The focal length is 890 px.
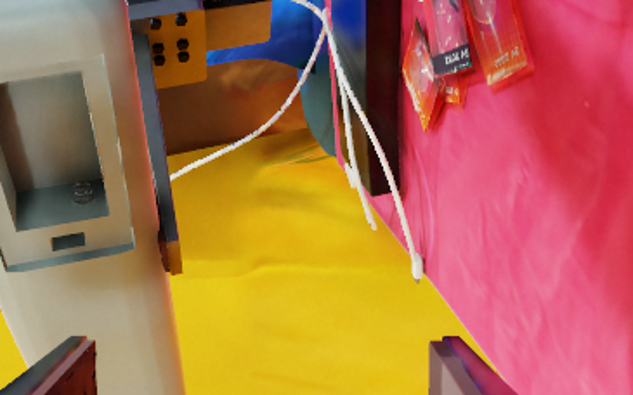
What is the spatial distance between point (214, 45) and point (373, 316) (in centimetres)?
31.8

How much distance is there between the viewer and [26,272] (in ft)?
0.76

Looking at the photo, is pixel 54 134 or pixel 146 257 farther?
pixel 146 257

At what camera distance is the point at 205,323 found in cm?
61.2

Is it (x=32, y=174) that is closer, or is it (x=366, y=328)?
(x=32, y=174)

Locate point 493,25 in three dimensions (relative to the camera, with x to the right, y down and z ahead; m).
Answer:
(0.079, -0.078, 0.401)

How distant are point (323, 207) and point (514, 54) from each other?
355 millimetres

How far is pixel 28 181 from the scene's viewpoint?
0.751 feet

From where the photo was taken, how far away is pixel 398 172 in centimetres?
57.2

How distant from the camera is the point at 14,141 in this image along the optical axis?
8.57 inches

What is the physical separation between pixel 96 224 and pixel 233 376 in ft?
1.15

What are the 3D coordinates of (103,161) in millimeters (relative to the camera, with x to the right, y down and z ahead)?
(-51, -9, 213)

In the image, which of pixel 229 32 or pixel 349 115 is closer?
pixel 229 32

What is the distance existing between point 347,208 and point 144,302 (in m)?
0.47

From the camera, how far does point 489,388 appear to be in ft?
0.49

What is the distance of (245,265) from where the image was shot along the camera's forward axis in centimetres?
66.6

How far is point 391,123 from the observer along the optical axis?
1.811ft
